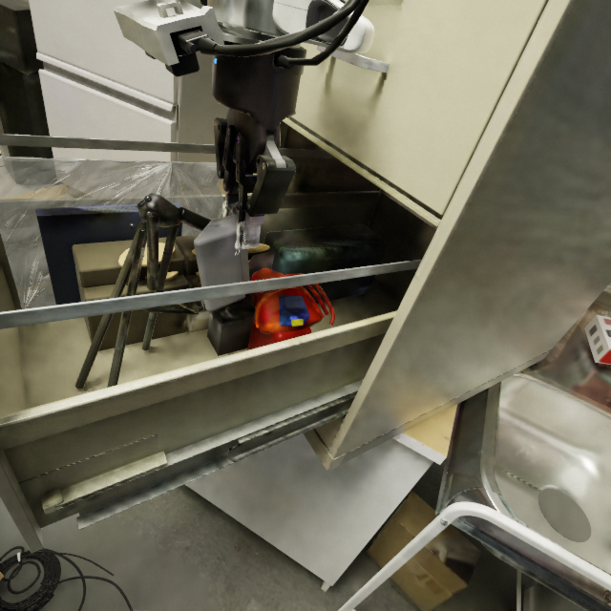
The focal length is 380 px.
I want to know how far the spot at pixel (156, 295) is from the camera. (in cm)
about 27.5 cm
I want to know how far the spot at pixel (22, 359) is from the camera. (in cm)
about 48.4 cm
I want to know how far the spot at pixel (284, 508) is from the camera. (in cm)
about 107.8 cm
